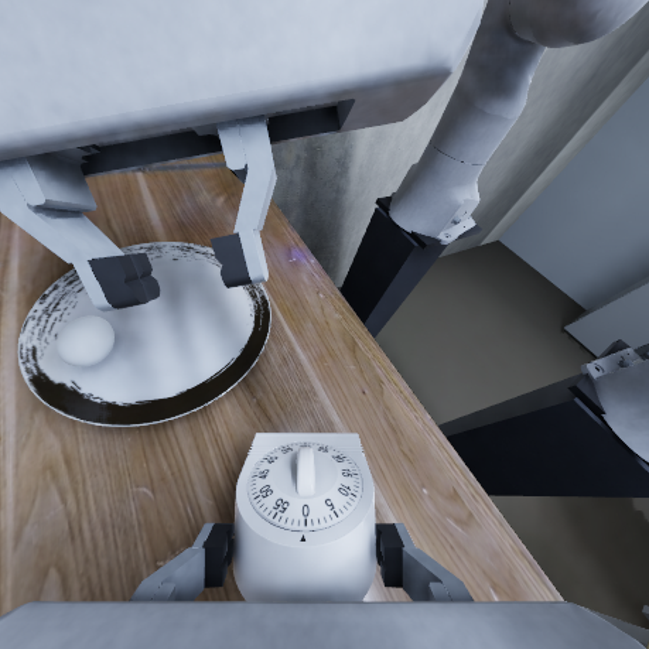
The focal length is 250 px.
When you look at this picture and think about how far things are from the camera, which would you say is nearer, the spot at (250, 439) or the spot at (246, 185)?
1: the spot at (246, 185)
2: the spot at (250, 439)
1
I wonder if the white timer seen at (283, 481) is further away from the camera than the white egg seen at (94, 334).
1: Yes
2: No
2
Determine whether the spot at (426, 570) is located at a distance greater than 200 mm from the camera.
1: Yes
2: No
2
